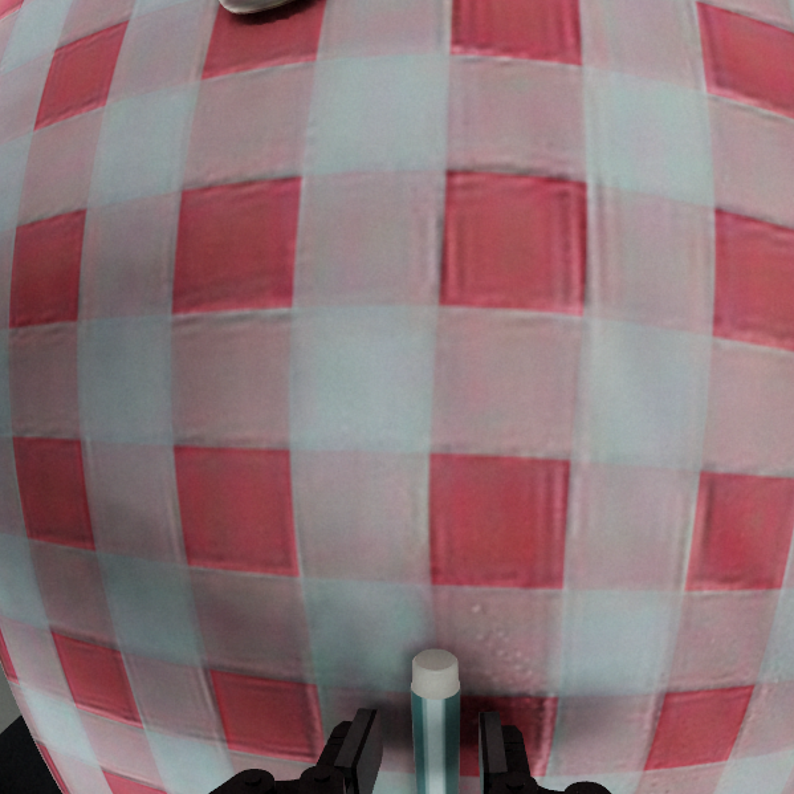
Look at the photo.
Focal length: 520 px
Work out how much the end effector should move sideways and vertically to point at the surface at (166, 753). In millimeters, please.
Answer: left by 117 millimeters, down by 33 millimeters
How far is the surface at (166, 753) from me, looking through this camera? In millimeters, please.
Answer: 170 millimeters
